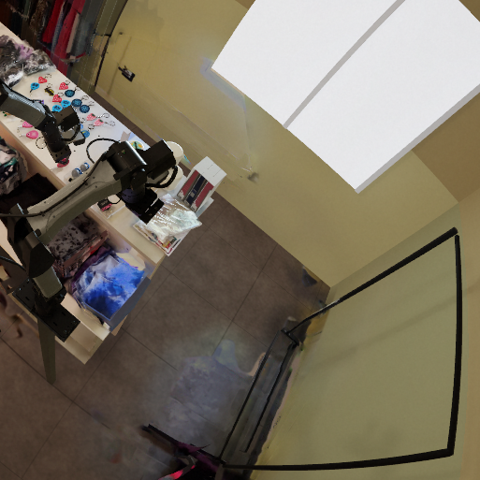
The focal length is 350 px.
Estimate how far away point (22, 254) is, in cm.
50.7
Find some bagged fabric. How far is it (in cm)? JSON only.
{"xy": [2, 50], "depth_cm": 103.0}
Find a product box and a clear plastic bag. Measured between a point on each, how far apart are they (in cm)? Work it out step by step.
Product box: pixel (196, 170), depth ≈ 121.2 cm
Clear plastic bag: pixel (168, 222), depth ≈ 121.7 cm
Offset in the image plane ≈ 20.8 cm
Depth offset = 121.7 - 121.2 = 0.5 cm
Distance = sqrt(offset in the image plane^2 + depth offset^2) = sqrt(20.8^2 + 0.5^2) = 20.8 cm
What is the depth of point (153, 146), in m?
0.661
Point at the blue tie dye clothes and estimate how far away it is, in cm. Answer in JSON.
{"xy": [117, 295], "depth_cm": 129.2}
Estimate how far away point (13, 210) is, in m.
0.478
